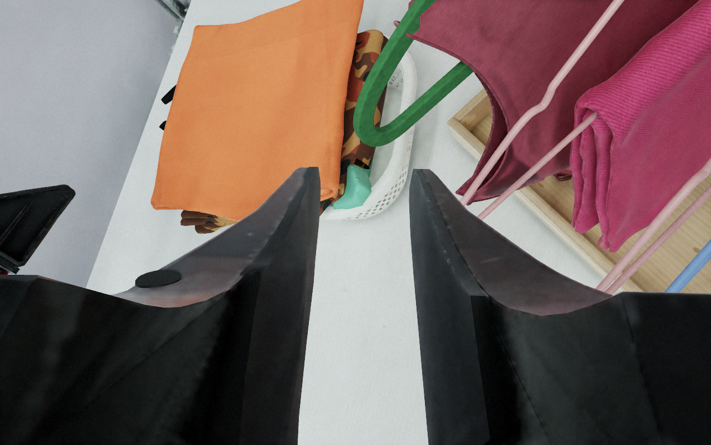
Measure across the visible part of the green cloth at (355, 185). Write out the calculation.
Actual span ≈ 3.0 cm
Edge pixels: (346, 181), (371, 193)
Span in the image = sqrt((371 - 346)^2 + (193 - 181)^2) = 28 px
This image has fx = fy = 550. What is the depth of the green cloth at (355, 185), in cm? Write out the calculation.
Depth = focal length * actual span / span in the image = 550 * 3.0 / 28 = 58.9 cm
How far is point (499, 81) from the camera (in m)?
0.314
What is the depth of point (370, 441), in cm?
61.9
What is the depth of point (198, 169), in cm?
66.6
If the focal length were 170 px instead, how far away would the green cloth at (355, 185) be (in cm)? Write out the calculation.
Depth = focal length * actual span / span in the image = 170 * 3.0 / 28 = 18.2 cm
